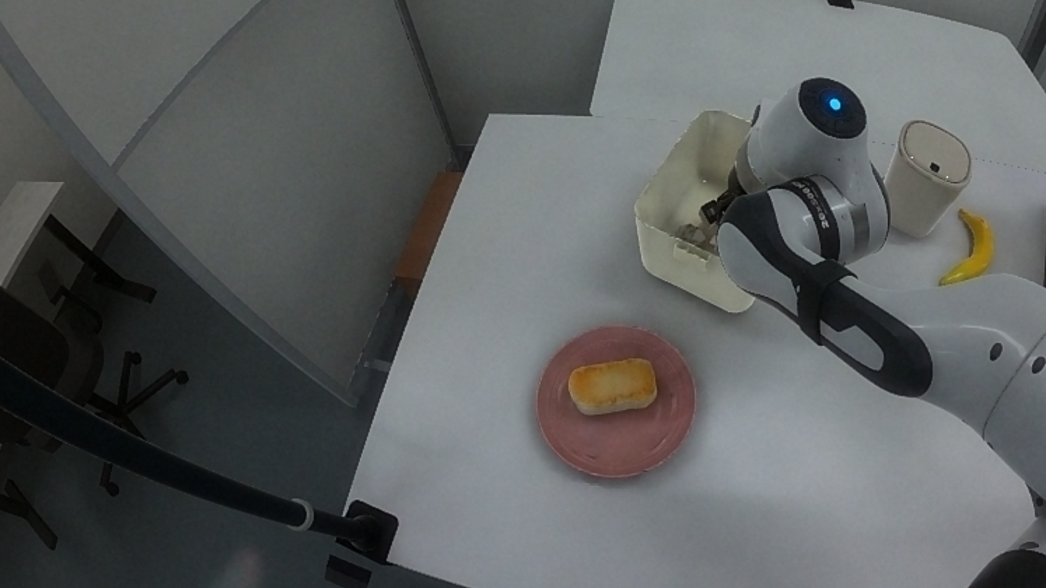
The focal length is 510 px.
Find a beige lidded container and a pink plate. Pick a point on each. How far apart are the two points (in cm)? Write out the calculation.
Beige lidded container: pixel (917, 189), depth ≈ 59.4 cm
Pink plate: pixel (635, 441), depth ≈ 58.0 cm
Gap in the image plane ≈ 54.8 cm
Depth gap = 59.4 − 58.0 = 1.4 cm
Distance = √(gap in the image plane² + depth gap²) = √(54.8² + 1.4²) = 54.8 cm
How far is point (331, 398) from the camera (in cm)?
151.4
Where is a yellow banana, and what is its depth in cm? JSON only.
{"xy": [985, 258], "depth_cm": 57.2}
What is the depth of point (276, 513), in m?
0.390
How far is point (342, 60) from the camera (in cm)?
121.6
